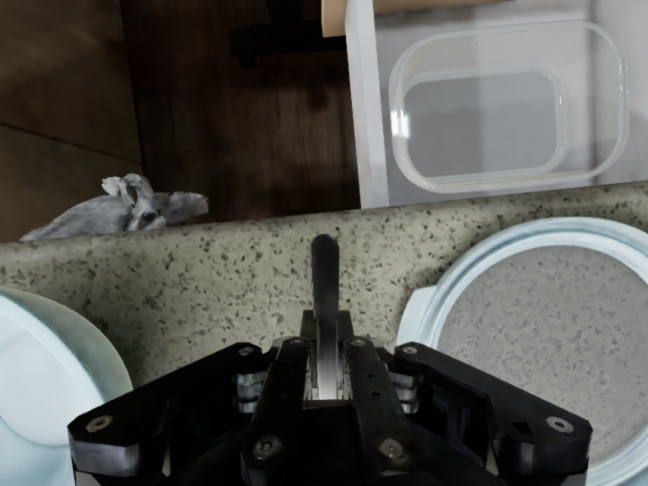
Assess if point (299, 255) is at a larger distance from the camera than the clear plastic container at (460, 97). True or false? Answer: False.
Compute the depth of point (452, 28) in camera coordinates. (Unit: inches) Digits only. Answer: 13.0
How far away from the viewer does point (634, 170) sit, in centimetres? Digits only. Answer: 30.3
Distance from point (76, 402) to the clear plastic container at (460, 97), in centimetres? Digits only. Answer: 39.6
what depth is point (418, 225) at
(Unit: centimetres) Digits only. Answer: 21.7
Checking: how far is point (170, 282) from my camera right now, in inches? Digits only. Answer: 8.6
